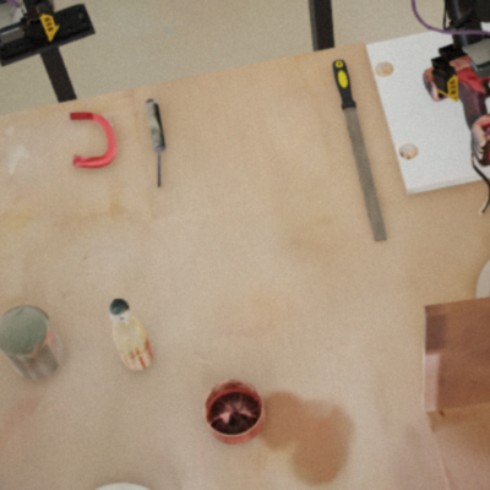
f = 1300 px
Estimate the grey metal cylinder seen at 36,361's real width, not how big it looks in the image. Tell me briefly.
roughly 0.3 ft

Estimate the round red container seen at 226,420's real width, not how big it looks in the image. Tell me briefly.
roughly 0.3 ft

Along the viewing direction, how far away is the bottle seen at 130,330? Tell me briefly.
Around 7.3 ft.

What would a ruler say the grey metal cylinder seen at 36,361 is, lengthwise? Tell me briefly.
0.5 ft or so.

